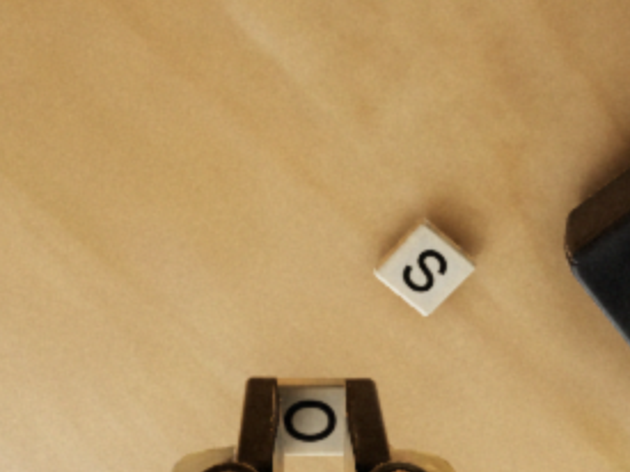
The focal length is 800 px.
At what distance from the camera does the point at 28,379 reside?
0.21 meters

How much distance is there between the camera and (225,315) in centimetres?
20.6

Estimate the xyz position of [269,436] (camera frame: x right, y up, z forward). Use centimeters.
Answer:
(-0.9, -3.9, 15.1)

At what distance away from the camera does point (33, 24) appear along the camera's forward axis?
18.2cm

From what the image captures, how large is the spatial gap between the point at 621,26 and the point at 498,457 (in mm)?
117

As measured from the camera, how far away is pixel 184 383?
0.21 meters

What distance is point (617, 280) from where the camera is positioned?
18.0cm

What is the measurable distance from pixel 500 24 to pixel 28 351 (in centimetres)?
14.3

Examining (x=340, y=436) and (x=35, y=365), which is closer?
(x=340, y=436)

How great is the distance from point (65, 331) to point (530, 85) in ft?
0.43

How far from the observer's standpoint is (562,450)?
0.22 metres

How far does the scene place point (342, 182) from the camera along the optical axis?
0.20 metres

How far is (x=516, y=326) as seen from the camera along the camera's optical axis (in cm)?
21.0

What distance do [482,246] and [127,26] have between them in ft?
0.33

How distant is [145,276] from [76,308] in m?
0.02

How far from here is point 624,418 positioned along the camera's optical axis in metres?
0.22

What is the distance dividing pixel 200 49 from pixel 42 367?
9.4cm

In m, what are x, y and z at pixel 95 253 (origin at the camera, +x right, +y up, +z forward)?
(-0.056, -0.005, 0.200)

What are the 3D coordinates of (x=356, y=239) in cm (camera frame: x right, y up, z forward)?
(1.0, -0.1, 20.1)
